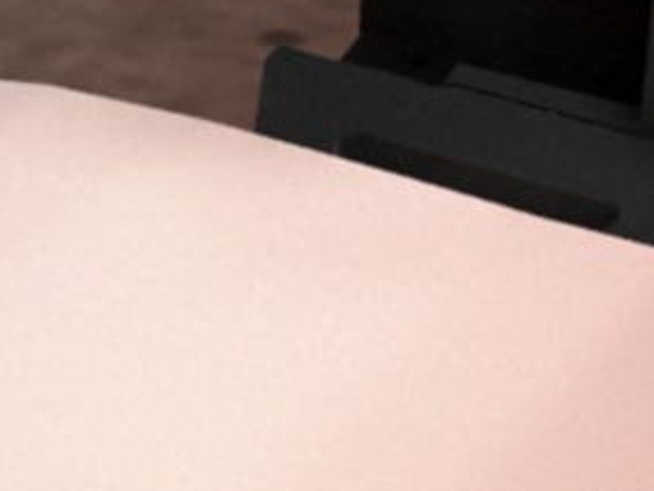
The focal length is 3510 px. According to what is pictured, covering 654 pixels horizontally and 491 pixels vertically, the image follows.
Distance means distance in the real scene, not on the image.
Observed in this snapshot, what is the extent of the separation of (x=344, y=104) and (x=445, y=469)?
0.403 ft

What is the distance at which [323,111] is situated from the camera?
0.43 metres

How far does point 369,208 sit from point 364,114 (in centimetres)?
6.2

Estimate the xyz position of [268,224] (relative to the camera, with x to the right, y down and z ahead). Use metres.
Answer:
(-0.006, -0.002, 0.362)

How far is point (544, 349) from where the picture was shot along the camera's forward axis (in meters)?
0.34

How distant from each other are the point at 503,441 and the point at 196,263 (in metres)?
0.05

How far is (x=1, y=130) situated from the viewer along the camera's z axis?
38.0 centimetres

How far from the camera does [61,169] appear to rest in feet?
1.22

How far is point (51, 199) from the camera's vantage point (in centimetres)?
36.3

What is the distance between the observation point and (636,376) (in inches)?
12.98

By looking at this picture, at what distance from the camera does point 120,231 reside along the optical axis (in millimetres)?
357

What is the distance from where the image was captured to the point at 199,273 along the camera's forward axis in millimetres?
350

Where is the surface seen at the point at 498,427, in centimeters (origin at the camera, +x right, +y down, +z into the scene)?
(1.6, 1.7, 32.1)

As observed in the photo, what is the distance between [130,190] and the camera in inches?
14.44

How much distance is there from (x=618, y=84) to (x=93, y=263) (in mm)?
121

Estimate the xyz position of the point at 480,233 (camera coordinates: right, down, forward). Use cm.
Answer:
(1.6, -0.1, 36.4)
